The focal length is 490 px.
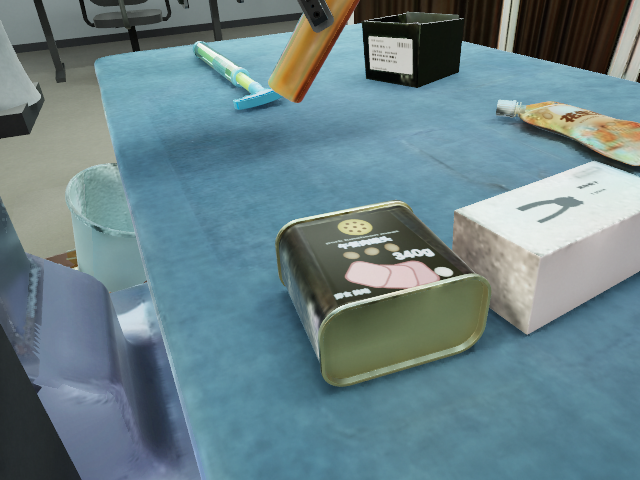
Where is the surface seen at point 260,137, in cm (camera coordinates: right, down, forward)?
(-7.0, -12.0, 57.5)

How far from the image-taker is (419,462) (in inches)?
8.54

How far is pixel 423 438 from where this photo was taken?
0.745 feet

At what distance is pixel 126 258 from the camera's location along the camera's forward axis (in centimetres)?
87.8

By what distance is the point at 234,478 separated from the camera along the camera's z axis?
0.215 m

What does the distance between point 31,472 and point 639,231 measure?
1.491 feet

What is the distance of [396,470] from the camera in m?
0.214

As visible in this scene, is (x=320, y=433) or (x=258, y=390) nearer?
(x=320, y=433)

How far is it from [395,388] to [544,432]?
0.071 metres

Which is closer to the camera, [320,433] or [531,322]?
[320,433]

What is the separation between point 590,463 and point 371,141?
1.306ft

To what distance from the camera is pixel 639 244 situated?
0.998 ft

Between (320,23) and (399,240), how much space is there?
0.275 metres

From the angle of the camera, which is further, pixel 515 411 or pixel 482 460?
pixel 515 411

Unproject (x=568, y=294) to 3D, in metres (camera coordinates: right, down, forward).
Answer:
(0.144, 0.032, 0.284)

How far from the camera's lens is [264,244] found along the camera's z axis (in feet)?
1.233

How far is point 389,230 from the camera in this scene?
0.936 feet
